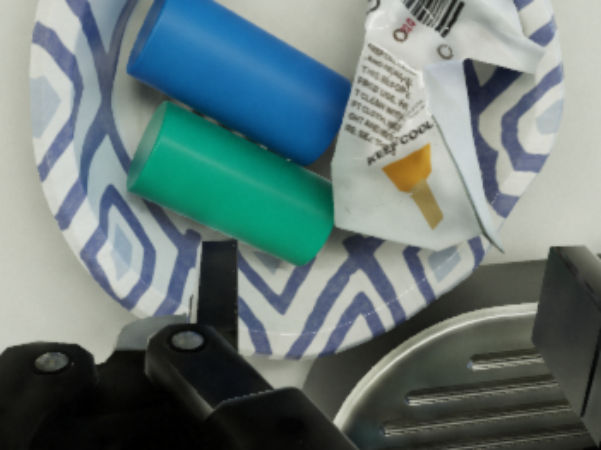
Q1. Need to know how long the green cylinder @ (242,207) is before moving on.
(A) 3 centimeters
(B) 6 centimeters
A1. (B) 6 centimeters

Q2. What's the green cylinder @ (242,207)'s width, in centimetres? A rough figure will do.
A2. 3 centimeters.

